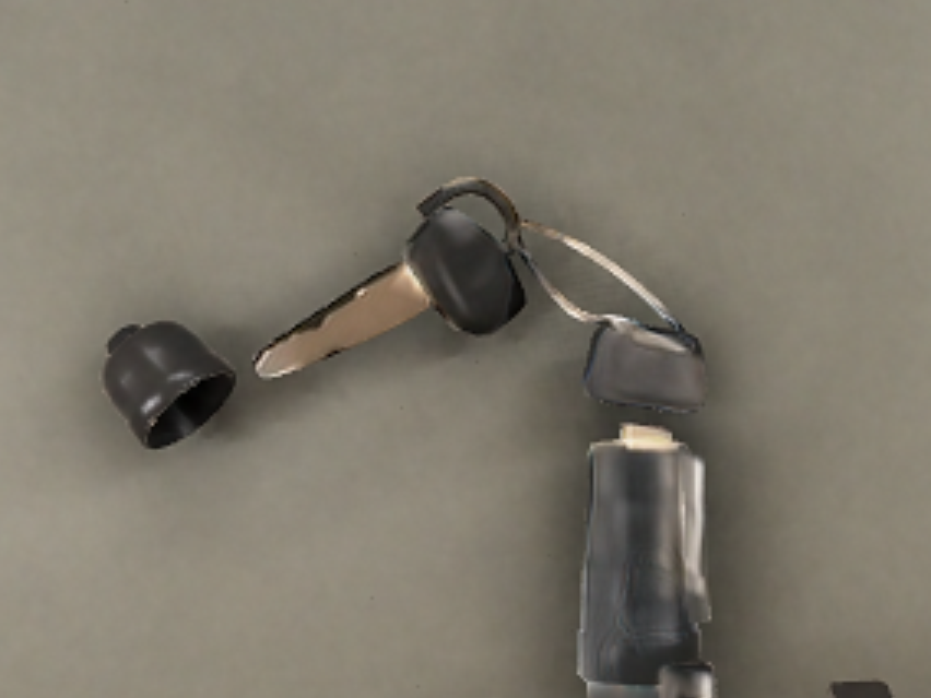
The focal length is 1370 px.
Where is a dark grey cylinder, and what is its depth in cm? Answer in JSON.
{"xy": [657, 660], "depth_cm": 21.5}
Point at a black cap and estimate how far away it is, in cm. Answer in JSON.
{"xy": [168, 394], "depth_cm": 22.1}
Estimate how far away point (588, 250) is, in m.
0.23
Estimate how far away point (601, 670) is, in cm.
21.7
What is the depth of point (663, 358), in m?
0.23
